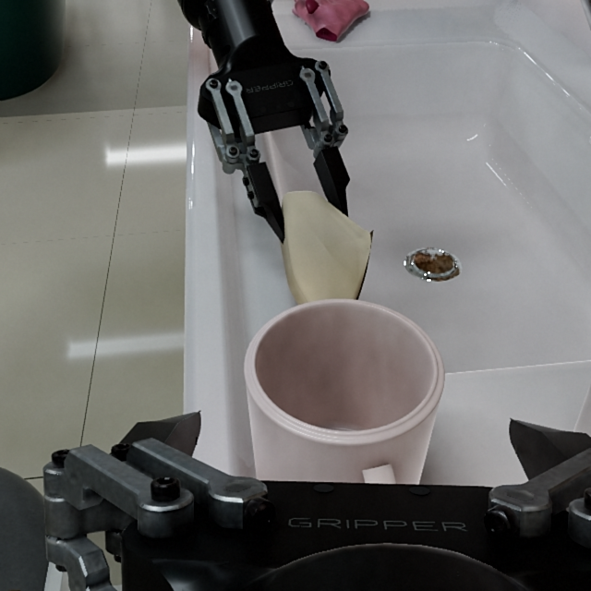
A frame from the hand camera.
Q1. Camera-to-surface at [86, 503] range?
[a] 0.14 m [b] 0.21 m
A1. a

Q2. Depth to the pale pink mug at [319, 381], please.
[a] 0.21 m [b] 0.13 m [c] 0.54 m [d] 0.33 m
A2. d

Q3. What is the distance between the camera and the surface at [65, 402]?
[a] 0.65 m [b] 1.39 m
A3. b

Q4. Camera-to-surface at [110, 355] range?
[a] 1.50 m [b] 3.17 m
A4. a

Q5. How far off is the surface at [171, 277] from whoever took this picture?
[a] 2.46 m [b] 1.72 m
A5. b

